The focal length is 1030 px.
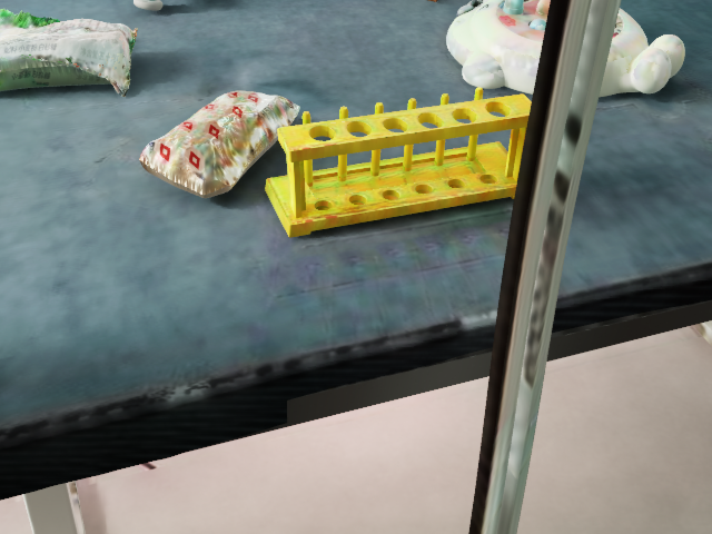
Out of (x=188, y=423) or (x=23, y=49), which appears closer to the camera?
(x=188, y=423)

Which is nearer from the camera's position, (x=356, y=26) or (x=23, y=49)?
(x=23, y=49)

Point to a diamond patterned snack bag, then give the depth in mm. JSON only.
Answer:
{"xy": [248, 128], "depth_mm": 950}

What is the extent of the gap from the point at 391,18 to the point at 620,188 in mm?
410

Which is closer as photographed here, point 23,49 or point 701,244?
point 701,244

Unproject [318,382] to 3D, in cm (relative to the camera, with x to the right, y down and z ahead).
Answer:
(-2.8, 8.7, 77.9)

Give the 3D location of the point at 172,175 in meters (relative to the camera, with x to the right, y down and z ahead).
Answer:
(-0.162, -0.081, 0.913)

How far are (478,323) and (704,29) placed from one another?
63.3 cm

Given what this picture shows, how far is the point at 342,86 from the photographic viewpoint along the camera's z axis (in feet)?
3.606

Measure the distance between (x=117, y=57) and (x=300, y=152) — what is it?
13.20 inches

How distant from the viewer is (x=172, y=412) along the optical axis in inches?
29.02

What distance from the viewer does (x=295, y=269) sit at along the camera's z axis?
852 mm

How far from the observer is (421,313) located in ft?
2.668

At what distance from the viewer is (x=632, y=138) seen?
1033 mm

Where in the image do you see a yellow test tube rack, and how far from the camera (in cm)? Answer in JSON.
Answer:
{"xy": [358, 191], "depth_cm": 92.7}

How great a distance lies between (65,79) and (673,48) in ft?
2.097

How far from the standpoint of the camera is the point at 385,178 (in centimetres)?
94.6

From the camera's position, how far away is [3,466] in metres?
0.710

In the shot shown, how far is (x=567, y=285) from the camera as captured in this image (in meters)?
0.846
